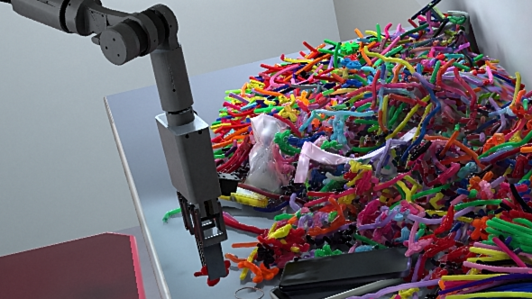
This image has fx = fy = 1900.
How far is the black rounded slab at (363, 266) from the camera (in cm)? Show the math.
Physical span ~ 16.7 cm
Edge pixels: (281, 277), (411, 260)
Apparent span = sqrt((411 - 281)**2 + (277 - 260)**2) = 131 px
Depth = focal length * physical span / apparent span = 1900 * 16.7 / 131 = 242.2 cm
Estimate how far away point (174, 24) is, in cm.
228.0
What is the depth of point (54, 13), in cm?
231.0
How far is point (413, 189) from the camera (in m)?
2.522
